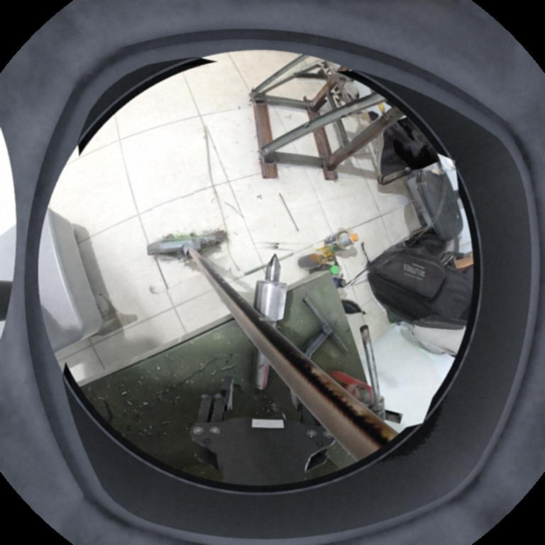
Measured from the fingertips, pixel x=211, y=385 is six centimetres away.
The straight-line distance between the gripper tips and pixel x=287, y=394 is seven centimetres.
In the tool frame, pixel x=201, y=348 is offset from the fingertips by six centimetres left, two centimetres up and three centimetres forward.
